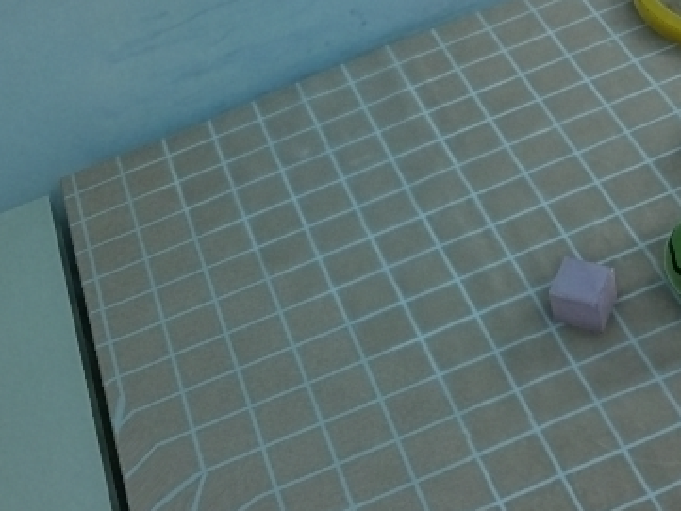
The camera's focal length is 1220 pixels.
From the look of it, the purple cube at (x=574, y=298) is ninety-one centimetres from the camera.
Of the spot at (x=625, y=38) and the spot at (x=432, y=472), the one farther from the camera is the spot at (x=625, y=38).
Out of the spot at (x=199, y=87) and the spot at (x=219, y=340), closest to the camera is the spot at (x=219, y=340).
In this image, the depth of the spot at (x=372, y=100) is roughly one hundred sixteen centimetres.
